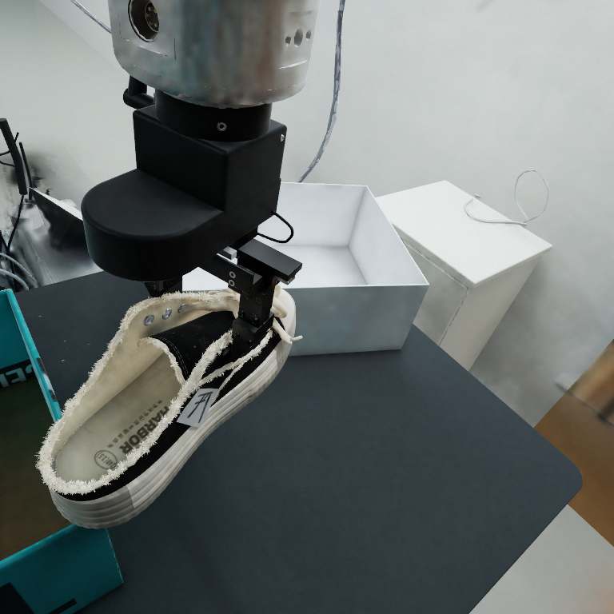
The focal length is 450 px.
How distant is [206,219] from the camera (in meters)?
0.24

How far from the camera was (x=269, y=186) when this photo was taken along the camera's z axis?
0.28 m

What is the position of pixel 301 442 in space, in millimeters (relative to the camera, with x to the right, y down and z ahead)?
(-8, 177, 593)

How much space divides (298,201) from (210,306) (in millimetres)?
499

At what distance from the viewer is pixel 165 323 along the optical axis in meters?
0.37

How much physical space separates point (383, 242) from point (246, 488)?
465 millimetres

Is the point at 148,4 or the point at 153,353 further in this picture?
the point at 153,353

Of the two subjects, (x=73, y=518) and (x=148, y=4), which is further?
(x=73, y=518)

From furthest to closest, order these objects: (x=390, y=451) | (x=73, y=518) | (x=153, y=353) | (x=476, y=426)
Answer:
(x=476, y=426), (x=390, y=451), (x=153, y=353), (x=73, y=518)

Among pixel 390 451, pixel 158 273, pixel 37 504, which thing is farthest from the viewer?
pixel 390 451

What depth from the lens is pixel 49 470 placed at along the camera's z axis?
11.44 inches

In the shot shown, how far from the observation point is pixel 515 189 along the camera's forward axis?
1.38 m

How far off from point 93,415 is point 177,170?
8.05 inches

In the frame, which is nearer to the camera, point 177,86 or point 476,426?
point 177,86

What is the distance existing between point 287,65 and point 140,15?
0.07m

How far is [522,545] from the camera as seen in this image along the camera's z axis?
21.37 inches

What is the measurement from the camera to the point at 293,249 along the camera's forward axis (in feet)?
2.97

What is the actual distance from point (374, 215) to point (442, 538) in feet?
1.73

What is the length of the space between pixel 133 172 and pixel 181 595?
404 millimetres

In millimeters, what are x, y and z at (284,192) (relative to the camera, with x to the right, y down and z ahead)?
(-41, -208, 825)

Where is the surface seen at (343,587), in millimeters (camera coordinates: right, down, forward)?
(38, 293, 475)

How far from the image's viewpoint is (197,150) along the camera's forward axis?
23.4cm

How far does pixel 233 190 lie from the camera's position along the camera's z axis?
0.814ft
